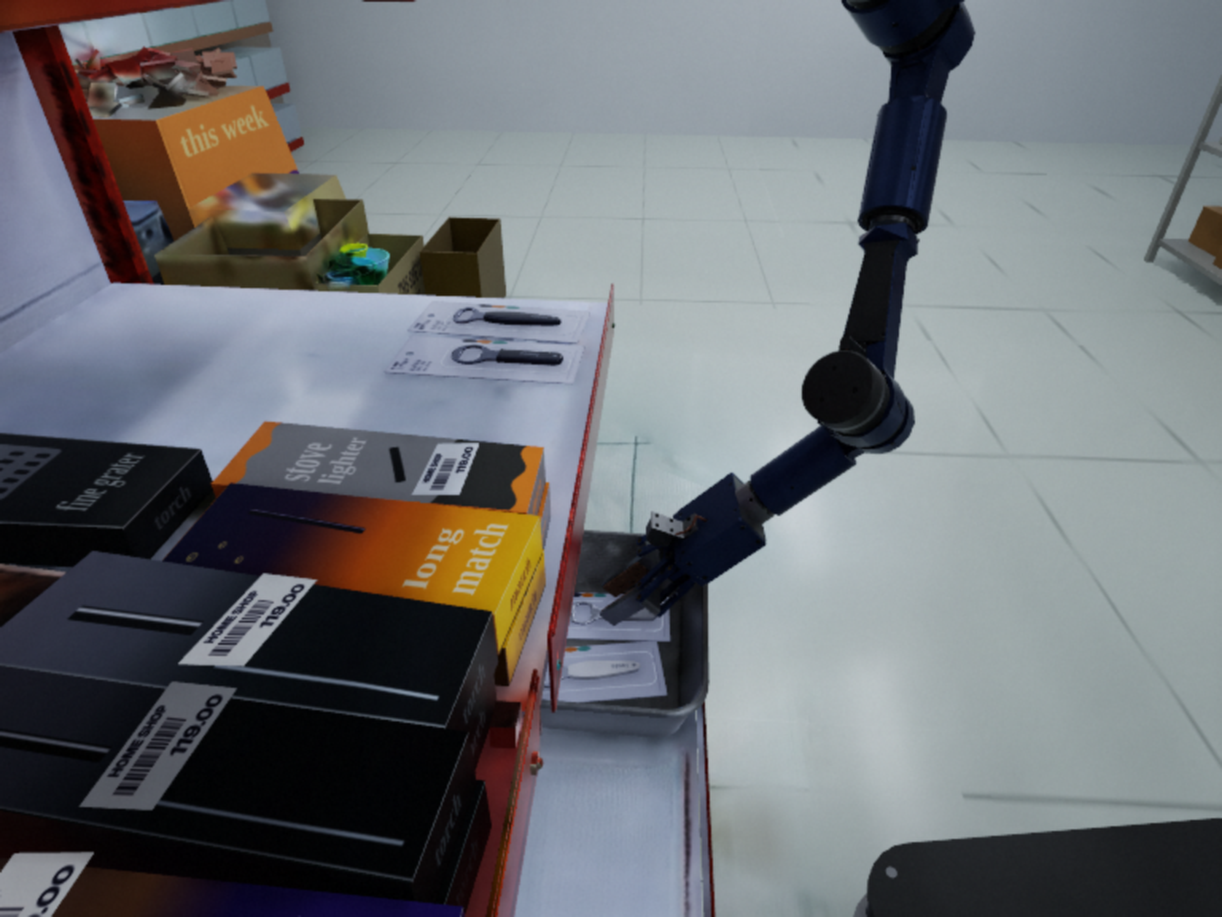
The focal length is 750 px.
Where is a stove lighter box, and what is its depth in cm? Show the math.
Position in the image: (382, 470)
Opposite edges: (234, 458), (545, 477)
Apparent span = √((545 - 234)² + (477 - 458)²) = 312 px
True span ≈ 18.2 cm
Distance = focal length × true span / apparent span = 750 × 18.2 / 312 = 43.8 cm
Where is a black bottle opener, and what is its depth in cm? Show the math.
Position in the image: (447, 363)
Opposite edges: (396, 354), (579, 365)
Apparent span = √((579 - 396)² + (365 - 354)²) = 183 px
True span ≈ 16.2 cm
Distance = focal length × true span / apparent span = 750 × 16.2 / 183 = 66.4 cm
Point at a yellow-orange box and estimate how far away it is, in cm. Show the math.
Position in the image: (524, 615)
Opposite edges: (498, 686), (544, 559)
Apparent span = √((544 - 498)² + (686 - 559)²) = 135 px
True span ≈ 7.4 cm
Distance = focal length × true span / apparent span = 750 × 7.4 / 135 = 41.1 cm
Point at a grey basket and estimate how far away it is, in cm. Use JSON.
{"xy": [619, 715], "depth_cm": 67.2}
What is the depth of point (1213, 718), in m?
1.470
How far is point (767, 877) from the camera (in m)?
1.218
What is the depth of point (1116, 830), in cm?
88.9
